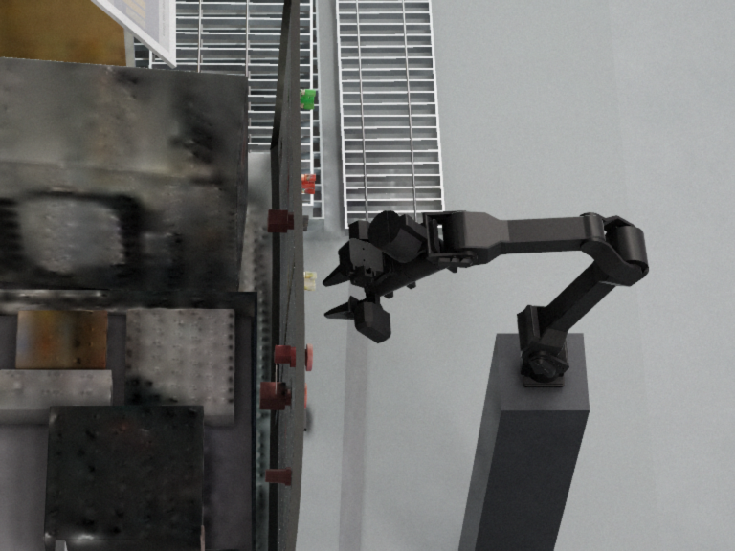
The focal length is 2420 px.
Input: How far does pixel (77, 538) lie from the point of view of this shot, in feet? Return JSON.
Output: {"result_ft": 11.7}
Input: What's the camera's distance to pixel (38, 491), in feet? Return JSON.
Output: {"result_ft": 12.1}
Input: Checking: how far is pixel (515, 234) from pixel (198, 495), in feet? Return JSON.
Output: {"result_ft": 2.0}
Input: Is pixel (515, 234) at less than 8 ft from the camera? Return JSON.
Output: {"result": false}
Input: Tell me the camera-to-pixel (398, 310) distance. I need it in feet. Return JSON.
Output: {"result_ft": 16.0}
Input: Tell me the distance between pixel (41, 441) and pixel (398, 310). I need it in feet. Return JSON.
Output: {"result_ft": 4.2}
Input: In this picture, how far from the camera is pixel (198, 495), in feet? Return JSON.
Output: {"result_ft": 11.8}
